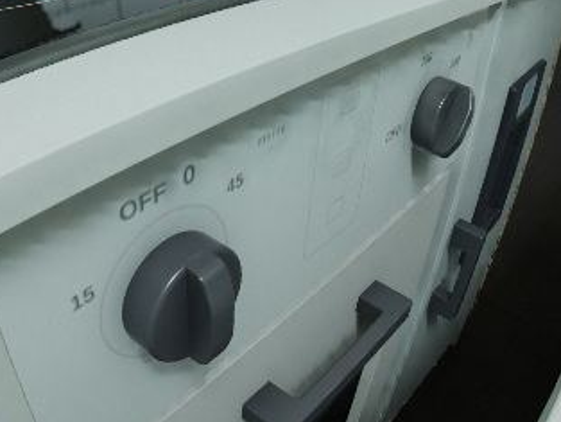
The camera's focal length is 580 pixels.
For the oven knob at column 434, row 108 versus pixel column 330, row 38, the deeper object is the oven knob at column 434, row 108.
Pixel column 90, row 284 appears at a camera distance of 14 centimetres.
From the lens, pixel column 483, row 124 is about 39 centimetres away.
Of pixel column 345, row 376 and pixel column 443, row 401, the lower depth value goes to pixel column 345, row 376.
